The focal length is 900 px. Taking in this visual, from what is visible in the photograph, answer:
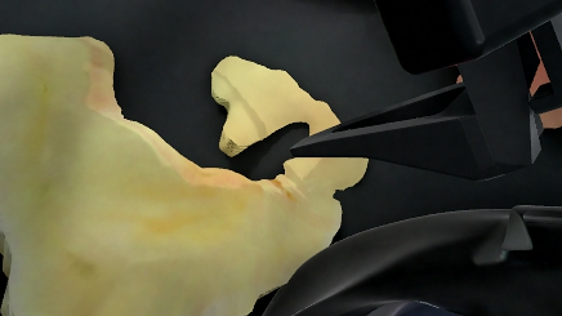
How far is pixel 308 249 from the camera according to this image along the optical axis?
536 millimetres

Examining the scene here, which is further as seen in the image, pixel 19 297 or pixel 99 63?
pixel 99 63

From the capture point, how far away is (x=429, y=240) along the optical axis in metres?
0.461

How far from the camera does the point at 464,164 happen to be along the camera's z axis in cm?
25.8

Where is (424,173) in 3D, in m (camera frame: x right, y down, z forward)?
(0.092, 0.010, 0.578)

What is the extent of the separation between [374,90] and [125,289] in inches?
8.41

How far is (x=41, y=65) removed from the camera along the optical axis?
56.6 cm

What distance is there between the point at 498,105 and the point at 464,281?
20.1 cm

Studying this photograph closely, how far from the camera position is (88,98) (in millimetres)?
550

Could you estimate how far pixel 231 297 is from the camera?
1.615 feet

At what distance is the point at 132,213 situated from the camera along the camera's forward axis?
0.496 meters

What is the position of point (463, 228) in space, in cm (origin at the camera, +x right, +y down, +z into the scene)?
(9.5, 3.7, 47.3)

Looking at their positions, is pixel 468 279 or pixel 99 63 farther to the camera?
pixel 99 63

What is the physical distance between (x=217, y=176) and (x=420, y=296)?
15.6 centimetres

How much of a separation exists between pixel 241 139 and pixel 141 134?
7.5 cm

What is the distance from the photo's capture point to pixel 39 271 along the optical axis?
48.6 cm

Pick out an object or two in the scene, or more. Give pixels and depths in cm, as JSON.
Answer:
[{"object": "pale yellow towel", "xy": [110, 266], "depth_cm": 48.2}]

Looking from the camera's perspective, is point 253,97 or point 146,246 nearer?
point 146,246
